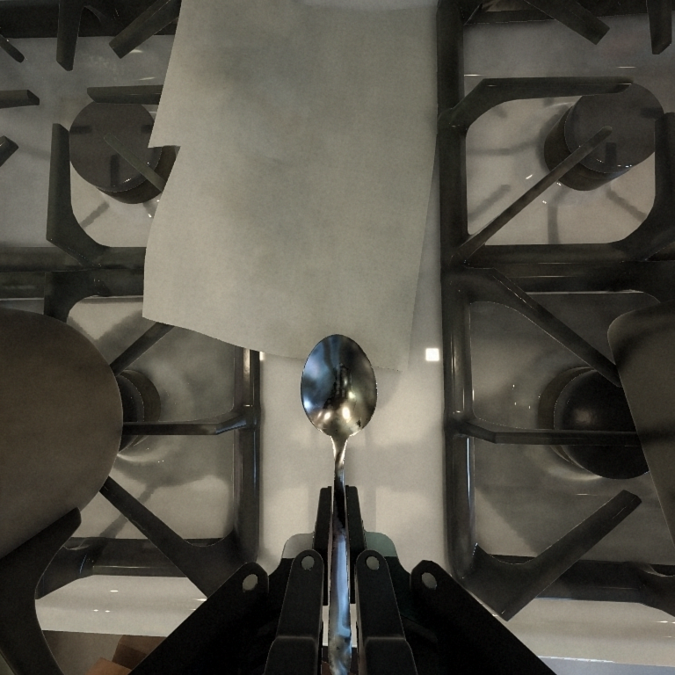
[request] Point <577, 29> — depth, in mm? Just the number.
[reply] 133
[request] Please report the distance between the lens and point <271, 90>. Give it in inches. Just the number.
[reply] 5.6
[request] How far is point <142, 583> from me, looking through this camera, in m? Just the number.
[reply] 0.155
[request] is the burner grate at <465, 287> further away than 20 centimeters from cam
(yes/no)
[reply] no
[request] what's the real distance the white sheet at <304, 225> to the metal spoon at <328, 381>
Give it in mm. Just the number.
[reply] 117
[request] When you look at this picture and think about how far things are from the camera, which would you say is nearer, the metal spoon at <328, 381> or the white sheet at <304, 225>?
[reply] metal spoon
